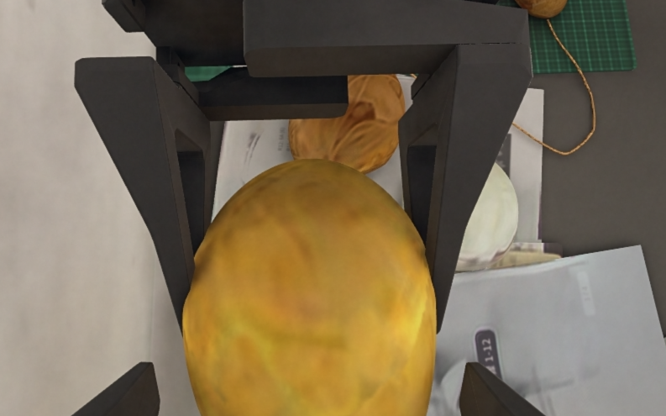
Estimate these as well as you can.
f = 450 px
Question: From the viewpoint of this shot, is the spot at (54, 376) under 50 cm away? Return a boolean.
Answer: True

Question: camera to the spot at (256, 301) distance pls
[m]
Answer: Approx. 0.103 m.

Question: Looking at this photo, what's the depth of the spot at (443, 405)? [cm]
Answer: Approx. 36.6 cm.

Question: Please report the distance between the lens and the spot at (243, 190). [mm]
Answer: Approx. 161 mm.

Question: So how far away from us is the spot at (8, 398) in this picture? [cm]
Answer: Approx. 22.0 cm.

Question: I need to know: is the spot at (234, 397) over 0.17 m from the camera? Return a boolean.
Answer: False

